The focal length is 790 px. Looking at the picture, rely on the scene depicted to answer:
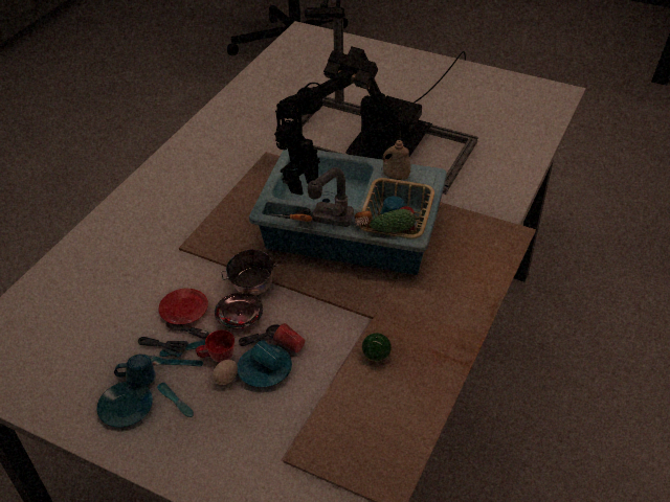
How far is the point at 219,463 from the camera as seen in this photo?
141.4cm

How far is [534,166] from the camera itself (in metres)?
2.01

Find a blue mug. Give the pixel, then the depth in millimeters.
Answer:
[136,366], 1512 millimeters

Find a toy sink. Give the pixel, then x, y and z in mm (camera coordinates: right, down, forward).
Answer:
[334, 214], at (-1, -77, 1686)

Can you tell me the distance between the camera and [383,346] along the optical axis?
5.021ft

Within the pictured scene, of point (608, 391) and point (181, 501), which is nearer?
point (181, 501)

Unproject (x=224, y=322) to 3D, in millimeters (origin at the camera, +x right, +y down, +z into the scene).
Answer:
(-227, 147, 1628)

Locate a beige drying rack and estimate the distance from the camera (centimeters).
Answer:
(400, 234), 165.1 centimeters

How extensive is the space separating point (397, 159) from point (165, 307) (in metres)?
0.60

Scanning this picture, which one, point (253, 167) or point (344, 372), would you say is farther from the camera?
point (253, 167)

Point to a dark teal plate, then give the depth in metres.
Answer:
[117, 404], 1.506 metres

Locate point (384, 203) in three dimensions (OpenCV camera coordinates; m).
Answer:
(0.110, -0.105, 1.753)

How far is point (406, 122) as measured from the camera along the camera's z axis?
6.379ft

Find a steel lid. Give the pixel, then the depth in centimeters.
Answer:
[245, 304], 166.9 centimeters

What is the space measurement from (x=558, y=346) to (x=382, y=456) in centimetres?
129.1

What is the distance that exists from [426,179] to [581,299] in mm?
1135

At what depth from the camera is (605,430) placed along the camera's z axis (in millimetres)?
2310

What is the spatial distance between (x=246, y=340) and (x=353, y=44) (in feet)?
3.95

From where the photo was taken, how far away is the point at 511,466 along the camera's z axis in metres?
2.23

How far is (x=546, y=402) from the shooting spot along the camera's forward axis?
7.822 feet

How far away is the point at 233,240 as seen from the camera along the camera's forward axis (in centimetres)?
182.0

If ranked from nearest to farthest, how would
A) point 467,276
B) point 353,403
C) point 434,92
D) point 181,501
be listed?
point 181,501
point 353,403
point 467,276
point 434,92

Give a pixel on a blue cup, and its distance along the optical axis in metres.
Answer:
(264, 355), 1.532 metres
